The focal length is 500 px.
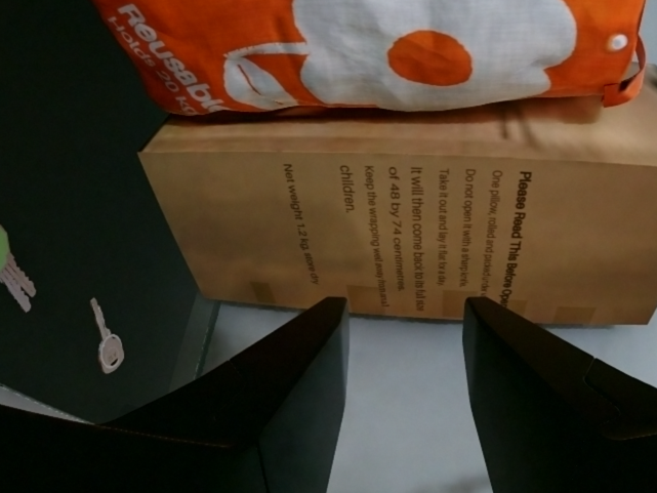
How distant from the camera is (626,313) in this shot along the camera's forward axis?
1.229ft

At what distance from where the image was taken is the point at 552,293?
1.223 ft

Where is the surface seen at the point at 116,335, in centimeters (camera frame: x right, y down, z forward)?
(-16.0, 6.7, 34.9)

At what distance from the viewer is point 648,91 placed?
331 mm

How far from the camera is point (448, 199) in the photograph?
325 mm

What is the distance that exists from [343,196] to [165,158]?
13.9cm

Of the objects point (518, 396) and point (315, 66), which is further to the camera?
point (315, 66)

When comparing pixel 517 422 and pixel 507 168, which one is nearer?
pixel 517 422

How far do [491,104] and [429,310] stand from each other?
18.1 cm

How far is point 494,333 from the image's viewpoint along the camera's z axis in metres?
0.070

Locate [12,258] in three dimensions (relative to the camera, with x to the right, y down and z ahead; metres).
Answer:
(-0.184, 0.009, 0.252)

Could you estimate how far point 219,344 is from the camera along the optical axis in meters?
0.511

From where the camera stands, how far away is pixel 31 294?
26.7cm

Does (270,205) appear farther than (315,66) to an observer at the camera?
Yes

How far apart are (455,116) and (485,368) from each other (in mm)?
288

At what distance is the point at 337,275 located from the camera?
0.409m

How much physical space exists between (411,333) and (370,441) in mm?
112
